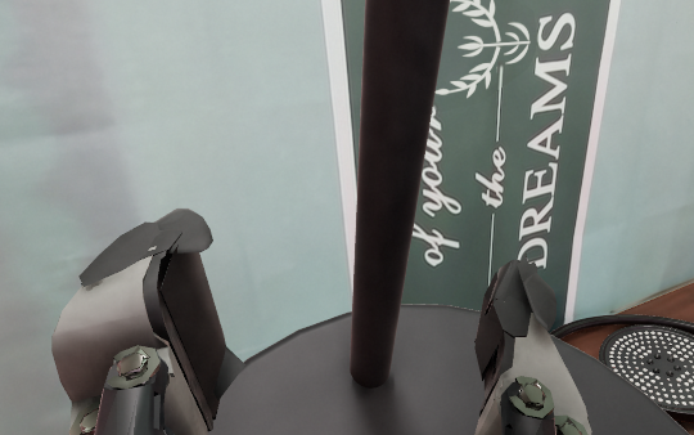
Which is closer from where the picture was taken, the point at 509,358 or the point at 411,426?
the point at 509,358

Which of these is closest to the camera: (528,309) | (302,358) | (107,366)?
(107,366)

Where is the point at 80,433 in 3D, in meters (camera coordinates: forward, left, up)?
(0.078, 0.050, -0.041)

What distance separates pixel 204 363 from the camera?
11.0 centimetres

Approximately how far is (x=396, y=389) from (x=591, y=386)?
11.1 centimetres

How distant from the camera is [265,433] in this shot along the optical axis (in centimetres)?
19.2

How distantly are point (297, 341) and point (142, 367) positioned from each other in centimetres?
15.8

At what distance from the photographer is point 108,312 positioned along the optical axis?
3.16 inches

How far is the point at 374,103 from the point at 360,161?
0.02 meters

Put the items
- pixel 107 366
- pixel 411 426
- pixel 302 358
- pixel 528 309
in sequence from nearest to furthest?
pixel 107 366, pixel 528 309, pixel 411 426, pixel 302 358

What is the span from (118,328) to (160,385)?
0.049ft

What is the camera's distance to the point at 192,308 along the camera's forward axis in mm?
101

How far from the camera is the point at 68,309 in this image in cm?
8.0

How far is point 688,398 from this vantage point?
1.315 feet

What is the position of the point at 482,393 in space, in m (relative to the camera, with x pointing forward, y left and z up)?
(0.211, -0.073, -0.094)

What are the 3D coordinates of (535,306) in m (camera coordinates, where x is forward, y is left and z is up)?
(0.099, -0.047, -0.023)

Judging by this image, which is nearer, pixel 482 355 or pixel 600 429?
pixel 482 355

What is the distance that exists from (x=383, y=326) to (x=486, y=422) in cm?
9.3

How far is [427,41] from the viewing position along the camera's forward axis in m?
0.11

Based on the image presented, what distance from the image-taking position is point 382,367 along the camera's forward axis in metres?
0.20

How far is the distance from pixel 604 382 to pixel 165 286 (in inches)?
9.40

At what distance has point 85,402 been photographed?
84 mm
